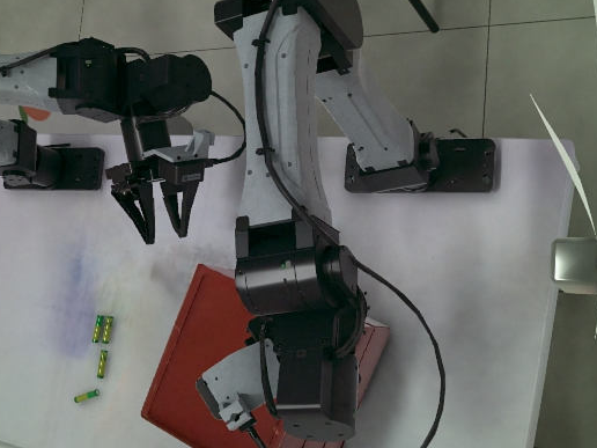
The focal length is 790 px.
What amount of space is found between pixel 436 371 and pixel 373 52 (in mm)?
1104

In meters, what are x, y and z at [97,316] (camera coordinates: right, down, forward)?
(-0.312, 0.144, 1.214)

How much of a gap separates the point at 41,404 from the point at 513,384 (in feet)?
2.41

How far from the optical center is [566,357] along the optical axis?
1.64 m

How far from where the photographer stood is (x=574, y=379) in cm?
162.4

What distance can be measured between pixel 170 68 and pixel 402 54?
1.10 meters

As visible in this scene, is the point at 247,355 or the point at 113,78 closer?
the point at 247,355

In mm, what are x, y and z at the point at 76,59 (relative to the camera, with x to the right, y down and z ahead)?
(-253, -188, 892)

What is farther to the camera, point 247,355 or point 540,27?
point 540,27

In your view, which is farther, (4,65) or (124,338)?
(124,338)

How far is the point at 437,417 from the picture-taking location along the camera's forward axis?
64.2 centimetres

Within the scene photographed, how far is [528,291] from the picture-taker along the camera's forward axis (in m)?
0.97

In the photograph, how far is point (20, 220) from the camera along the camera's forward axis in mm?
1322

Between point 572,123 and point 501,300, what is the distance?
85.8cm

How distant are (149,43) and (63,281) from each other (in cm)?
112.0

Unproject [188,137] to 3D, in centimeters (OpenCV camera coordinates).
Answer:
(-17.1, -13.4, 121.1)

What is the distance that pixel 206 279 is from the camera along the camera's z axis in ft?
2.98

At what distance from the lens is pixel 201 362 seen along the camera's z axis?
35.13 inches

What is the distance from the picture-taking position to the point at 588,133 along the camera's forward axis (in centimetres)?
169.1

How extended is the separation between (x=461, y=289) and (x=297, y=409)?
47.7 centimetres

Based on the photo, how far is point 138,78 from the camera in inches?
35.98

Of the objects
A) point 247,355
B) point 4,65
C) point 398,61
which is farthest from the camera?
point 398,61

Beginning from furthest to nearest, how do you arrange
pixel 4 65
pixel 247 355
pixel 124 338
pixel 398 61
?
pixel 398 61 > pixel 124 338 > pixel 4 65 > pixel 247 355
